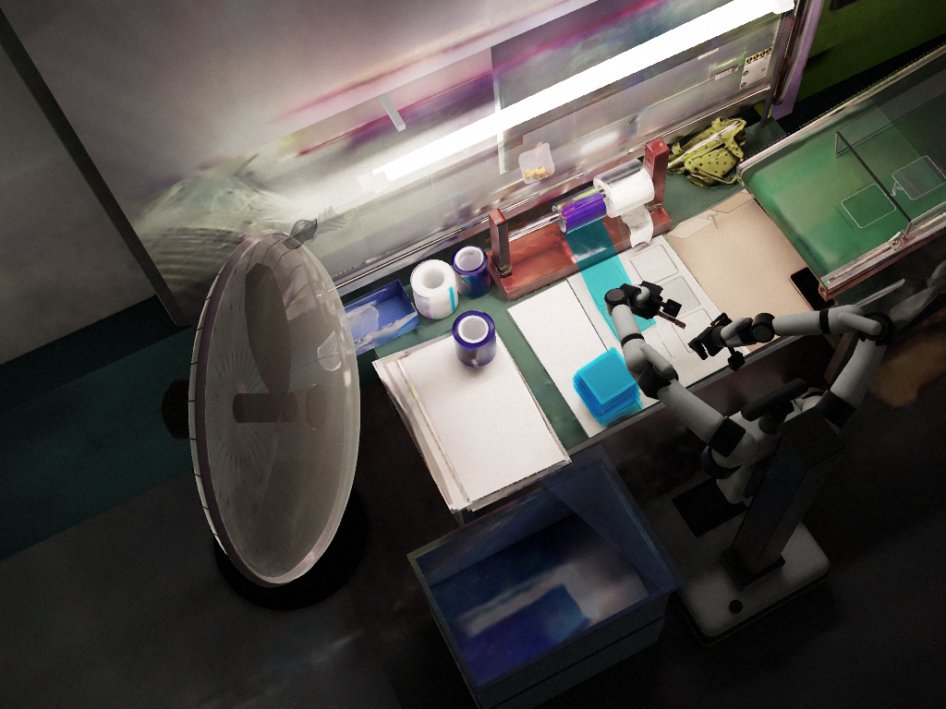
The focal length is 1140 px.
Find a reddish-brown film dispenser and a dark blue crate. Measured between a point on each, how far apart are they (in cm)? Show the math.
Reddish-brown film dispenser: at (607, 229), depth ≈ 352.9 cm
Dark blue crate: at (540, 611), depth ≈ 346.0 cm
Gap across the image ≈ 119.0 cm
Depth gap = 352.9 - 346.0 = 6.9 cm
Straight-line distance = sqrt(gap across the image^2 + depth gap^2) = sqrt(119.0^2 + 6.9^2) = 119.2 cm
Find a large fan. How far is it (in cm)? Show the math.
Location: (301, 378)
Edges: (165, 426), (360, 415)
Apparent size = sqrt((360 - 165)^2 + (426 - 415)^2) = 195 px
Actual size ≈ 52.4 cm
Depth = focal length * actual size / apparent size = 1140 * 52.4 / 195 = 306.3 cm
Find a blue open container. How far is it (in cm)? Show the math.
Location: (374, 319)
Edges: (367, 293), (389, 340)
Apparent size = sqrt((389 - 367)^2 + (340 - 293)^2) = 52 px
Actual size ≈ 15.7 cm
Depth = focal length * actual size / apparent size = 1140 * 15.7 / 52 = 344.2 cm
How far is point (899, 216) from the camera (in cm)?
324.0
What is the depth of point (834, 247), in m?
3.253
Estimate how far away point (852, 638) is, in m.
3.695
